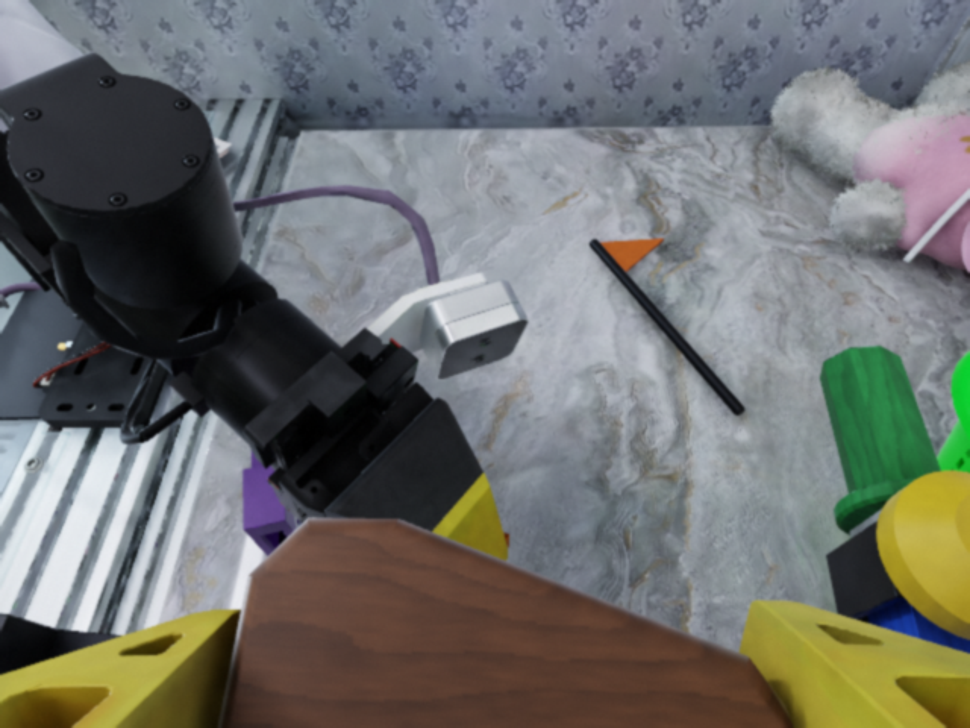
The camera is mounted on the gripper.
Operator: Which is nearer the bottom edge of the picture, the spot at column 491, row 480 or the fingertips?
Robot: The fingertips
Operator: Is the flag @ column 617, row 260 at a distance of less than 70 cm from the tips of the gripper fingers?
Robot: Yes
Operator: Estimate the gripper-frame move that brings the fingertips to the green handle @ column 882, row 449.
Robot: Right 10.4 cm; down 1.6 cm; forward 7.3 cm
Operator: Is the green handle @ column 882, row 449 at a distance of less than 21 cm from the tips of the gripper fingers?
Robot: Yes
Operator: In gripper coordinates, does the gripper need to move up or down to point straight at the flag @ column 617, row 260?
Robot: Down
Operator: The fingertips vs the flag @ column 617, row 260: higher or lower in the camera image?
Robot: Lower
